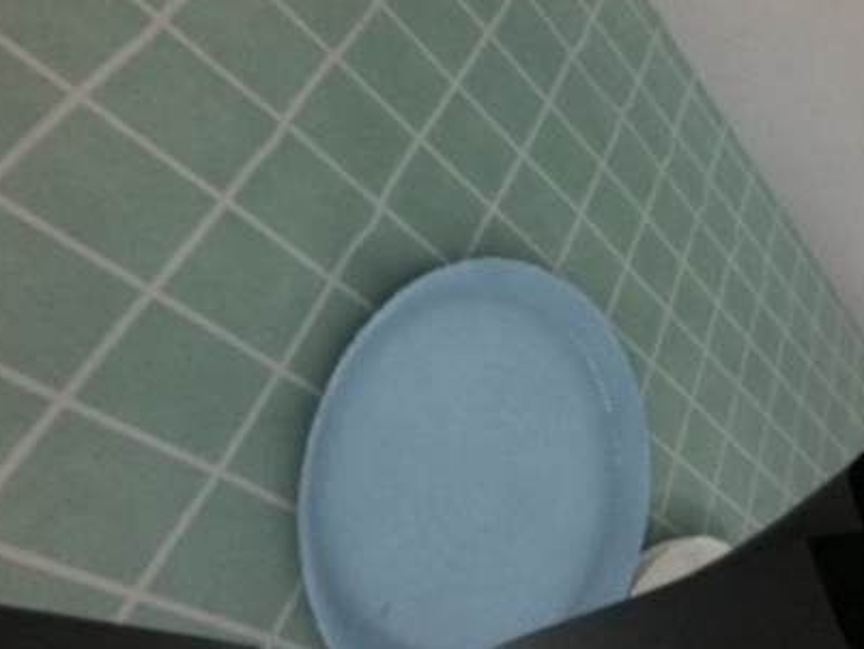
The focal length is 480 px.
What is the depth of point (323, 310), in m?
0.180
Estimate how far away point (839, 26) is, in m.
0.289
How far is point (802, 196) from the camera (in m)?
0.391
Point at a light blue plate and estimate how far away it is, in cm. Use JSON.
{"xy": [458, 488], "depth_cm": 20.1}
